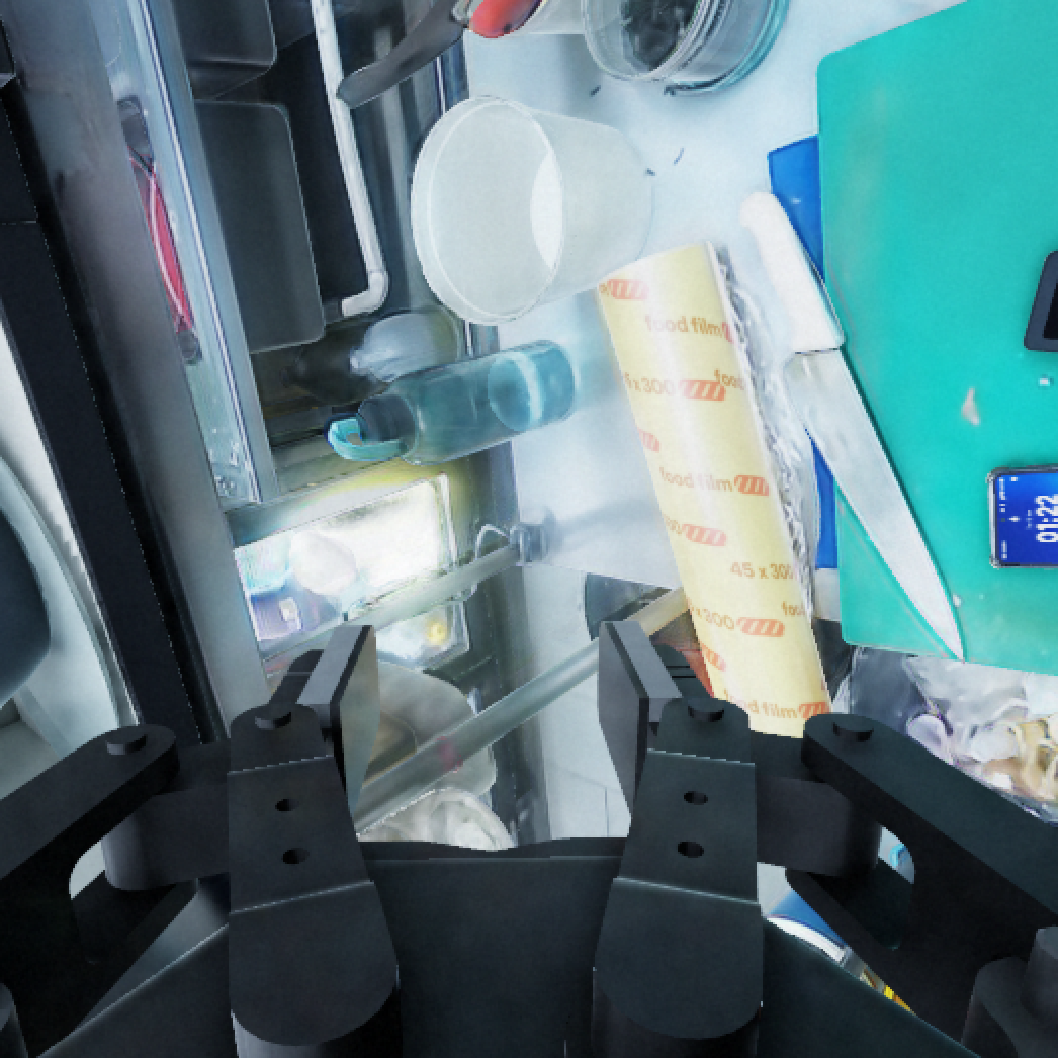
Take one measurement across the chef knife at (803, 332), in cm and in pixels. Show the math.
True size: about 34.8 cm
Endpoints: (750, 194), (903, 588)
Size in pixels = sqrt((903 - 750)^2 + (588 - 194)^2) = 423 px
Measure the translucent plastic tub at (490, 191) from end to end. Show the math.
True size: about 21.8 cm
Endpoints: (413, 190), (640, 250)
Size in pixels = sqrt((640 - 413)^2 + (250 - 190)^2) = 235 px
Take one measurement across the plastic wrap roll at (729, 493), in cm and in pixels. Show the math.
True size: about 13.9 cm
Endpoints: (661, 513), (815, 470)
Size in pixels = sqrt((815 - 661)^2 + (513 - 470)^2) = 160 px
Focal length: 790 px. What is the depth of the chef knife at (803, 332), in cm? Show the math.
Depth = focal length * true size / size in pixels = 790 * 34.8 / 423 = 65.0 cm
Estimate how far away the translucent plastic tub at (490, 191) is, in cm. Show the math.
Depth = focal length * true size / size in pixels = 790 * 21.8 / 235 = 73.3 cm
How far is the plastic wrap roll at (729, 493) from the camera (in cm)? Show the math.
Depth = focal length * true size / size in pixels = 790 * 13.9 / 160 = 68.6 cm
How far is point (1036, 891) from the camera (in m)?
0.076
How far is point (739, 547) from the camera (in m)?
0.690
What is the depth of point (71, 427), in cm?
33.6
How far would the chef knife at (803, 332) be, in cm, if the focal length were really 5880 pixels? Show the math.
Depth = focal length * true size / size in pixels = 5880 * 34.8 / 423 = 483.7 cm
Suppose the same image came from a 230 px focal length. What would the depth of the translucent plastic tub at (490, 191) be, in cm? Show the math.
Depth = focal length * true size / size in pixels = 230 * 21.8 / 235 = 21.3 cm
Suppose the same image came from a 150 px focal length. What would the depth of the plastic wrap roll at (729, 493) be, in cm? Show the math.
Depth = focal length * true size / size in pixels = 150 * 13.9 / 160 = 13.0 cm
